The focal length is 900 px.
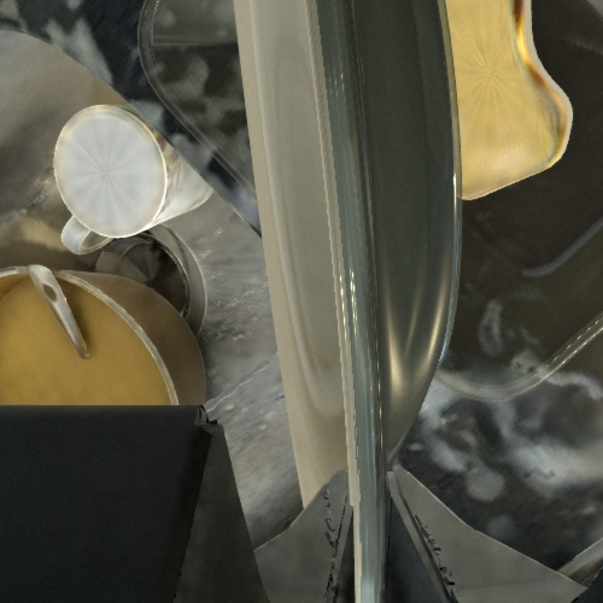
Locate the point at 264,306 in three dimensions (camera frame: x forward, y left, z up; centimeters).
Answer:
(63.8, 2.6, -0.4)

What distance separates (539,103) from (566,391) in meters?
0.128

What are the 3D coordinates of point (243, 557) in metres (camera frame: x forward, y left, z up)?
(0.028, 0.002, -0.008)

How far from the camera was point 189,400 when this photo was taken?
0.612 meters

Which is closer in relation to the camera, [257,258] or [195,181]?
[195,181]

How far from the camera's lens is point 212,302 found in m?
0.655

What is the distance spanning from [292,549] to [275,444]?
1.922 feet

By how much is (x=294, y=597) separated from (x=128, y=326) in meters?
0.560

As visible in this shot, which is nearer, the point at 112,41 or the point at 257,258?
the point at 112,41

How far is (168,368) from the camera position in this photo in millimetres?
587

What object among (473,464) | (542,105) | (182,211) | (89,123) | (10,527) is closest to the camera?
(10,527)

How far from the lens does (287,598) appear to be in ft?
0.233

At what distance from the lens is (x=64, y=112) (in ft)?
2.108

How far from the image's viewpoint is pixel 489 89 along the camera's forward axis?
0.336 m

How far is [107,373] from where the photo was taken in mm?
637

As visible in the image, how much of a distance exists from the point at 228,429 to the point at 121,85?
1.050 feet

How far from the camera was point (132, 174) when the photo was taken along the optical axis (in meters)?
0.554
